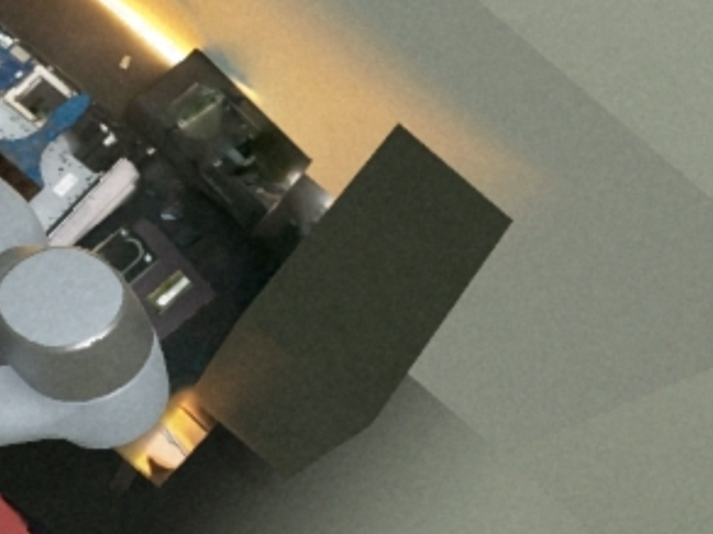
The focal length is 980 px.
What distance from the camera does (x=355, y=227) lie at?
3.466 ft

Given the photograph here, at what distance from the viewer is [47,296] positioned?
62.6cm

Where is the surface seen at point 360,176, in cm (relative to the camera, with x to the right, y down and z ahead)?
(0.3, -9.8, 108.2)

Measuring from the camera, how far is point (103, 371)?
24.15 inches

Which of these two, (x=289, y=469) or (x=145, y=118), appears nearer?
(x=289, y=469)

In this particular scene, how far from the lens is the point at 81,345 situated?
598mm

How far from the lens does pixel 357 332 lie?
1012 mm

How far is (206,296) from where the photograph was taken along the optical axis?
1325 mm

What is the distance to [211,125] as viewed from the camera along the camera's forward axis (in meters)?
1.387

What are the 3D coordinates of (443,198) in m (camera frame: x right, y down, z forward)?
(0.095, -0.075, 1.105)

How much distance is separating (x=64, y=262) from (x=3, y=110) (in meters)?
0.770

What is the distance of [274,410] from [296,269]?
19.5cm

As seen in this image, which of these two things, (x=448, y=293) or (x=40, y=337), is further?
(x=448, y=293)

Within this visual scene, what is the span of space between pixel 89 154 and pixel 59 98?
9.4 centimetres

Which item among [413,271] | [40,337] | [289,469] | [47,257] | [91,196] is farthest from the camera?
[91,196]

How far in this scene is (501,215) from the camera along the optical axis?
3.681 ft

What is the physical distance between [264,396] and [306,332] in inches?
5.75
